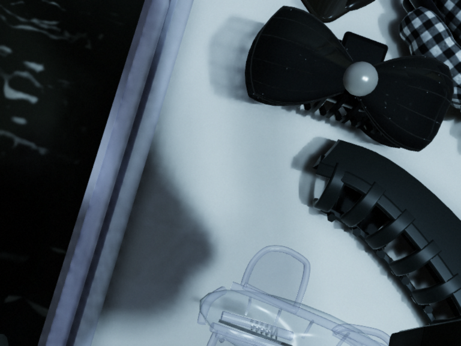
My fingers vs the black bow hair clip near (418, 84): how far apart, left to right?
Right by 6.9cm.
Q: Based on the wrist camera image, which vertical direction must the end effector shift to point directly at the black bow hair clip near (418, 84)?
Up.
Which way should the end effector shift to line up with point (313, 157), left or right?
Right.
